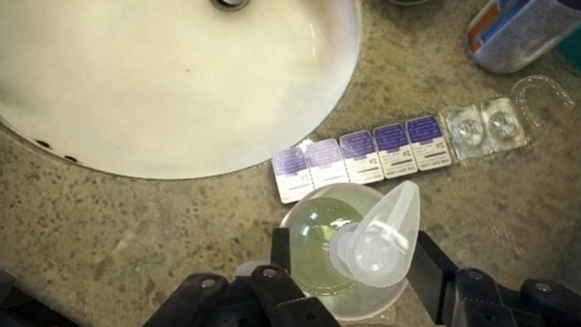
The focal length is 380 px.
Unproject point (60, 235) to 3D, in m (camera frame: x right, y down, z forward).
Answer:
(-0.185, 0.058, 0.304)

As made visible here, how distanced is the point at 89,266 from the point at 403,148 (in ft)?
0.894

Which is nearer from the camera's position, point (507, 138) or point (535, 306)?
point (535, 306)

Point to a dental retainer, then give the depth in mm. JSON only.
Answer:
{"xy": [554, 96], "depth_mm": 337}

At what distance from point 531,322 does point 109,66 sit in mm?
493

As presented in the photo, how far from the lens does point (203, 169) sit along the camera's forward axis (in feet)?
1.284

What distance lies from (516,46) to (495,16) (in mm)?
29

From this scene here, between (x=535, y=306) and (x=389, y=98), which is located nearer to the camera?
(x=535, y=306)

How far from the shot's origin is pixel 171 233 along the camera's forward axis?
0.308 meters

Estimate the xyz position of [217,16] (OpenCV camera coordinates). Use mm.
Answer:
(-99, -200, 513)

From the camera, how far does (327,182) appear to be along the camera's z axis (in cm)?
31.3

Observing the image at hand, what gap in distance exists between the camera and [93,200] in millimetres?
311

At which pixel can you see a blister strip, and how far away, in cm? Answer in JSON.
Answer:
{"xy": [409, 155], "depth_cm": 31.8}

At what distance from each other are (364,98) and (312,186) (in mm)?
93

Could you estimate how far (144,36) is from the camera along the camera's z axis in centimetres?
49.1

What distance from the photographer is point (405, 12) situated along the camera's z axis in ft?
1.164

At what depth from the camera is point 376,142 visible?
32.0 cm

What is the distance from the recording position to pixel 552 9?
25.8 cm

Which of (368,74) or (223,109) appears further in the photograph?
(223,109)
